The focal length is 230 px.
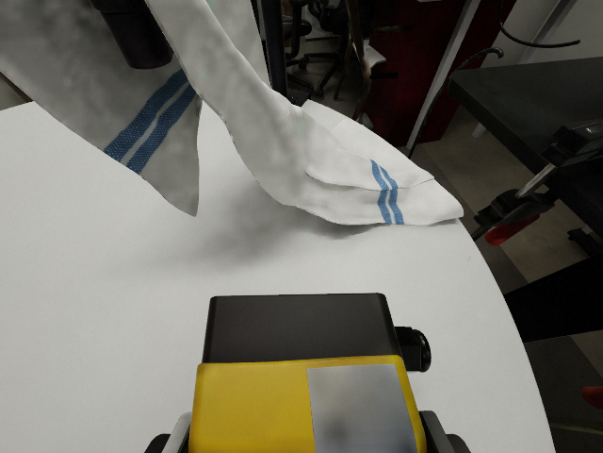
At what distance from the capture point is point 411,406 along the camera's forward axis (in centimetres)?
7.6

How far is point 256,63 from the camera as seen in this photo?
0.219 m

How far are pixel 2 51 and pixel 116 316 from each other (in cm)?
20.7

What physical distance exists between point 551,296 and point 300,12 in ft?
5.530

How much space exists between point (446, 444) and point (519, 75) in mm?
461

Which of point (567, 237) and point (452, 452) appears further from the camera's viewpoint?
point (567, 237)

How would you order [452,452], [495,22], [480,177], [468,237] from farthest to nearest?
[480,177]
[495,22]
[468,237]
[452,452]

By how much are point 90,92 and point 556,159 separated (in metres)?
0.353

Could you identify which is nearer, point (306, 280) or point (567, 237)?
point (306, 280)

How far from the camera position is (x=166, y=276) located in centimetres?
25.0

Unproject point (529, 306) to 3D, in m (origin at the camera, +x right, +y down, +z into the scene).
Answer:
(0.338, 0.118, 0.325)

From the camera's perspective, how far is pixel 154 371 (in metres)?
0.203

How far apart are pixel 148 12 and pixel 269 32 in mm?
257

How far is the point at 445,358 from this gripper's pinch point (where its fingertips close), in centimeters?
16.4

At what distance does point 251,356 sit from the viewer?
0.289 ft

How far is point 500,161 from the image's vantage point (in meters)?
1.309

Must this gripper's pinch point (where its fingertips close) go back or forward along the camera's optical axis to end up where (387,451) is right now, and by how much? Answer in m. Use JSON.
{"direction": "back", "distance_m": 0.030}

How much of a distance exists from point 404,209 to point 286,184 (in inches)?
5.96

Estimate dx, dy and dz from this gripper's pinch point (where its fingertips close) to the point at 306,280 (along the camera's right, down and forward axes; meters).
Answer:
(0.003, -0.016, 0.141)

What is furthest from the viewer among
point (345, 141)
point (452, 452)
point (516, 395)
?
point (345, 141)

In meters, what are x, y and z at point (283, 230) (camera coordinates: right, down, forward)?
(-0.021, 0.005, 0.276)

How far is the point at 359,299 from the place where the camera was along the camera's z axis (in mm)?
96

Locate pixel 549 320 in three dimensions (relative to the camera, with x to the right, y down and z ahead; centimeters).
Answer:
(34.3, 13.0, 30.2)

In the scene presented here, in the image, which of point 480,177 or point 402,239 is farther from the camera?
point 480,177

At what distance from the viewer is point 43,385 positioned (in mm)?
202

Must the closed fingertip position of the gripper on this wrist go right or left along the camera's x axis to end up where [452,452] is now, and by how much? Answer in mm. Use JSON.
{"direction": "right", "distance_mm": 44}

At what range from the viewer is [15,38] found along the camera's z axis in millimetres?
127
